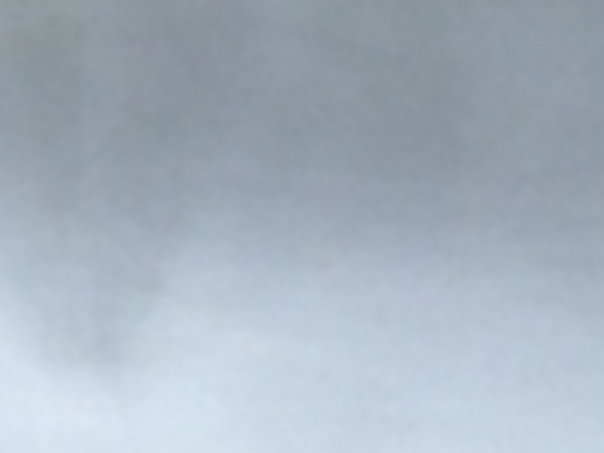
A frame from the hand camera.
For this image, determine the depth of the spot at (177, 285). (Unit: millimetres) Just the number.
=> 153
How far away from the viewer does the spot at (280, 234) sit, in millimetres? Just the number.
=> 147
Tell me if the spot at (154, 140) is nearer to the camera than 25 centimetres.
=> yep
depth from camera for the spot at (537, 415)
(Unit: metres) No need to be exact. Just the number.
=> 0.15
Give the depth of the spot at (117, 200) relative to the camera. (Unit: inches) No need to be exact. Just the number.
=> 6
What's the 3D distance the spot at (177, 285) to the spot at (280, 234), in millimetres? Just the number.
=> 17
